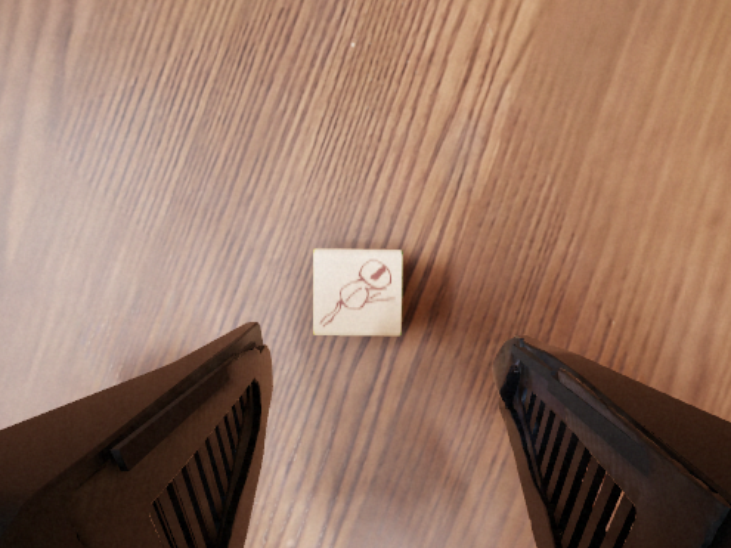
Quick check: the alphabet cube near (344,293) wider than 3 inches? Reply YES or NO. NO
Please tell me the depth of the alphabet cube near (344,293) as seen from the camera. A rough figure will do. Roughly 6 inches.
